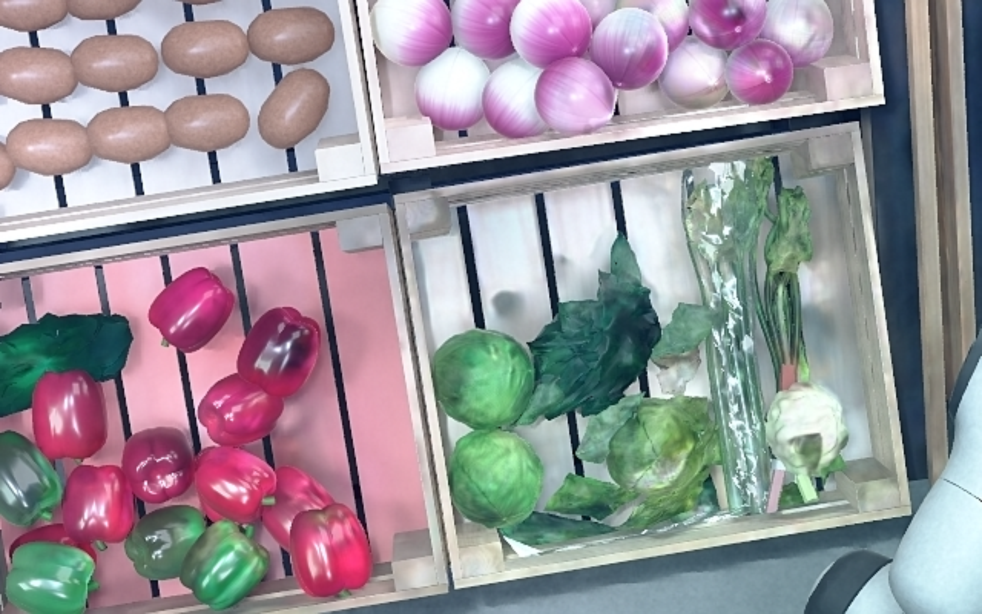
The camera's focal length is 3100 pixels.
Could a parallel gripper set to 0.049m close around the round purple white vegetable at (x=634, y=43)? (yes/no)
no

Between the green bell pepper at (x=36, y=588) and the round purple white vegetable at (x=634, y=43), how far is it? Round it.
around 0.7m

